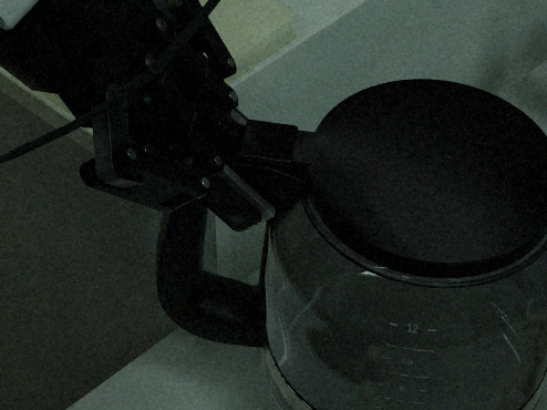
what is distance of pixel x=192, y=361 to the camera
37.4 inches
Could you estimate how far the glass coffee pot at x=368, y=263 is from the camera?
30.9 inches
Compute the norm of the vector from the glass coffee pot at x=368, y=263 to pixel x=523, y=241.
2.8 inches
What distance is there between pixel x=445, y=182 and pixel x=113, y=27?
6.7 inches
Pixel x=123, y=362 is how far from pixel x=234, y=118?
10.7 inches
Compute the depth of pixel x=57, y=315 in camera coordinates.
42.5 inches
